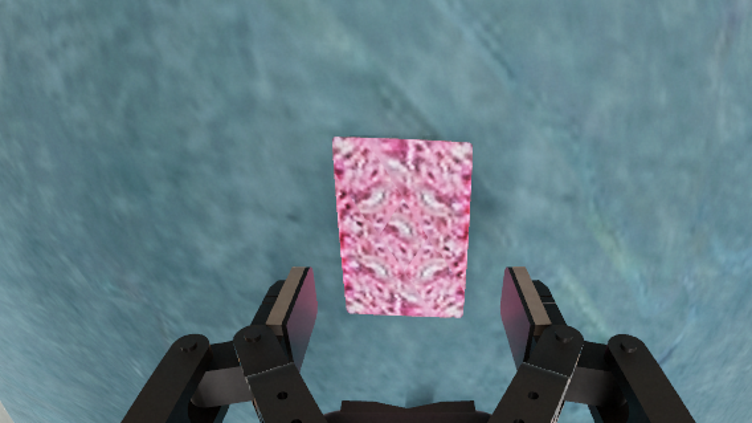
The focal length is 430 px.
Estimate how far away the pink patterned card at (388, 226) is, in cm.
18.9
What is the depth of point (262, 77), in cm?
16.0
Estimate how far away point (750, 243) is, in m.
0.19
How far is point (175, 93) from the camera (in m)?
0.16
